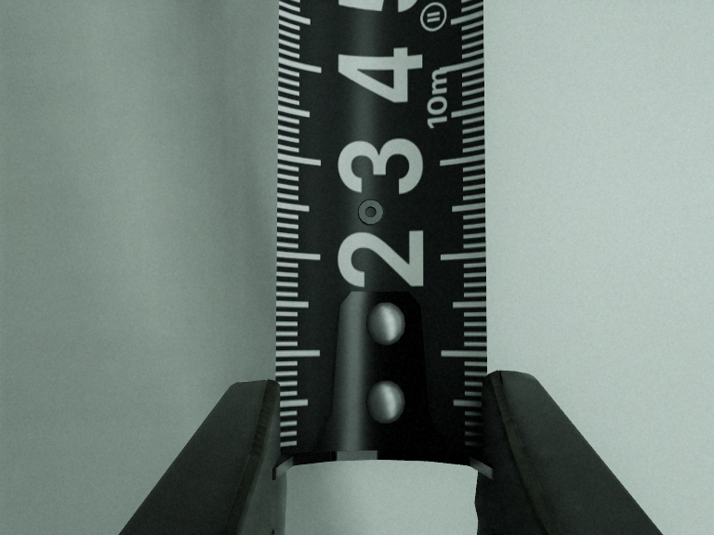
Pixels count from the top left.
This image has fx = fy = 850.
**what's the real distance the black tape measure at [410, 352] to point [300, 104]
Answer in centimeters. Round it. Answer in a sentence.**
Point [300, 104] lies at a distance from the black tape measure at [410, 352] of about 3 centimeters.

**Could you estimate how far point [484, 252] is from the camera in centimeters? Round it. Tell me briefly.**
Looking through the camera, point [484, 252] is about 9 centimeters away.

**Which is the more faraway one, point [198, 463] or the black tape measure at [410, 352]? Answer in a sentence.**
Given point [198, 463] and the black tape measure at [410, 352], the farther one from the lens is the black tape measure at [410, 352].

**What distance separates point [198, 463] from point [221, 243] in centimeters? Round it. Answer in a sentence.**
In the real scene, point [198, 463] and point [221, 243] are separated by 10 centimeters, point to point.

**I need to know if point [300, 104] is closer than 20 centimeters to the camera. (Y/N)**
Y

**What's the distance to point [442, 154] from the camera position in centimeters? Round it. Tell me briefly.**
Looking through the camera, point [442, 154] is about 9 centimeters away.

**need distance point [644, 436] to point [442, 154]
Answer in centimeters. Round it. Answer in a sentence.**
The real-world distance between point [644, 436] and point [442, 154] is approximately 9 centimeters.

